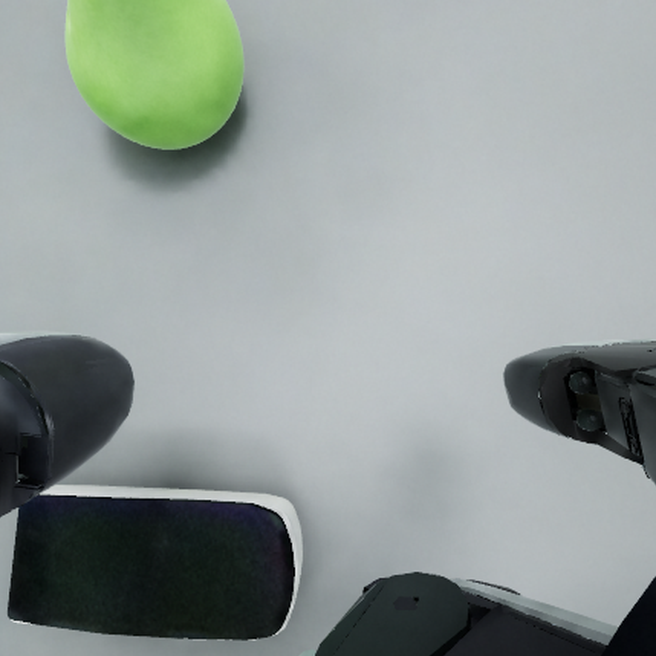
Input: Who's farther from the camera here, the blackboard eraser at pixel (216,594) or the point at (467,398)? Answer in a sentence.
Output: Measured from the camera, the farther of the blackboard eraser at pixel (216,594) and the point at (467,398) is the point at (467,398).
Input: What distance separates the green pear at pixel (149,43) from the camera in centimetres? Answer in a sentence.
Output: From the viewpoint of this photo, the green pear at pixel (149,43) is 15.6 centimeters away.
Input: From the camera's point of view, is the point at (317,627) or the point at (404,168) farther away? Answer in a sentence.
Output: From the camera's viewpoint, the farther of the point at (404,168) and the point at (317,627) is the point at (404,168).
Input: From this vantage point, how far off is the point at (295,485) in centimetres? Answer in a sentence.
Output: Looking through the camera, the point at (295,485) is about 18.6 centimeters away.
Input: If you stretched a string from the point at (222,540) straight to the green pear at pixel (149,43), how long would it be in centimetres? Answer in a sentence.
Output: The distance separating the point at (222,540) and the green pear at pixel (149,43) is roughly 18.8 centimeters.
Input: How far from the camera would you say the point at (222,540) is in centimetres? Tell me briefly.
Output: The point at (222,540) sits 15.6 centimeters from the camera.
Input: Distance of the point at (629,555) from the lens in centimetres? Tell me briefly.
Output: The point at (629,555) sits 17.4 centimeters from the camera.
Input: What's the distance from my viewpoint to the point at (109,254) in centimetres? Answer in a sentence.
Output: The distance between the lens and the point at (109,254) is 20.8 centimeters.
